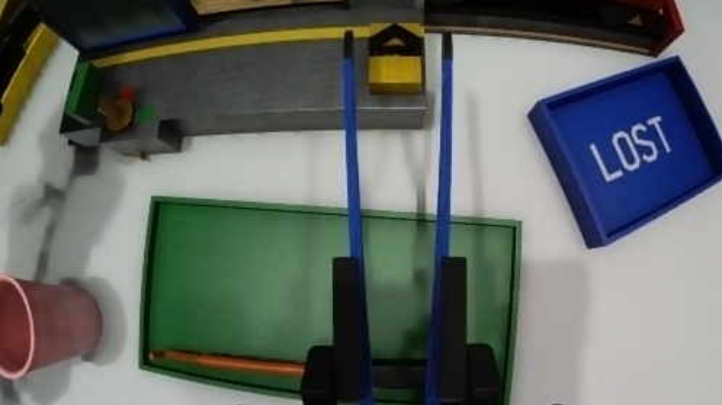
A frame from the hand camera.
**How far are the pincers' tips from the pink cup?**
0.23 m

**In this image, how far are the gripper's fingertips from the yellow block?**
0.18 m

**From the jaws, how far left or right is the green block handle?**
Left: 0.19 m

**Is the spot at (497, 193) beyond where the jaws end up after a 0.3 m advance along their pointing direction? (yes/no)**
No

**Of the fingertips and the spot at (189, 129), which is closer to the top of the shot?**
The spot at (189, 129)

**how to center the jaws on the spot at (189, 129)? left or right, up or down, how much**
Left: 0.15 m / up: 0.03 m

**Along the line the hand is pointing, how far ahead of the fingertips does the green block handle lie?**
0.13 m

